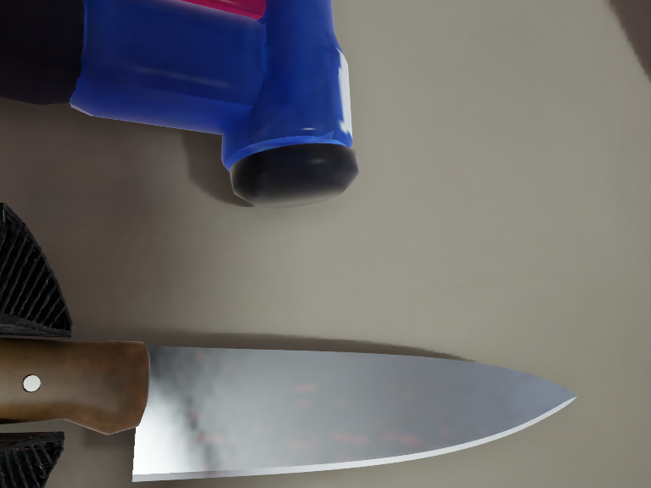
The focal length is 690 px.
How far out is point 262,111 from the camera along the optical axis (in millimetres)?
226

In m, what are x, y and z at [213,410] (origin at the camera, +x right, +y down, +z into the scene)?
(-0.034, 0.050, 0.208)

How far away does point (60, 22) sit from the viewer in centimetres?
19.9

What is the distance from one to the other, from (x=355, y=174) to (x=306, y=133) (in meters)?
0.025

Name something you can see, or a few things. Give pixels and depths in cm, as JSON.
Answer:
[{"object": "long knife", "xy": [78, 382], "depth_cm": 18.3}]

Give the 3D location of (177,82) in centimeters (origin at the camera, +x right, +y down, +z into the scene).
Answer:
(-4.6, -5.0, 21.4)

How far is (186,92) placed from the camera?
216 millimetres

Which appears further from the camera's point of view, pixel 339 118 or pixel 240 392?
pixel 339 118

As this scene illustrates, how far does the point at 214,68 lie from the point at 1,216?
93 millimetres

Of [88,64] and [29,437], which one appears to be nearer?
[29,437]

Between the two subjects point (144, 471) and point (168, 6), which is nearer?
point (144, 471)

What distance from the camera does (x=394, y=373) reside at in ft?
0.806

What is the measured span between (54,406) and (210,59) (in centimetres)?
11.4

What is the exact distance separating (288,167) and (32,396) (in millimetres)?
100

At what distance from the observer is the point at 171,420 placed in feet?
0.660

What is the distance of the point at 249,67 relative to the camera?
0.745ft

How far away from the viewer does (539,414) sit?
0.923 ft

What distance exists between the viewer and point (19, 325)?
6.20 inches
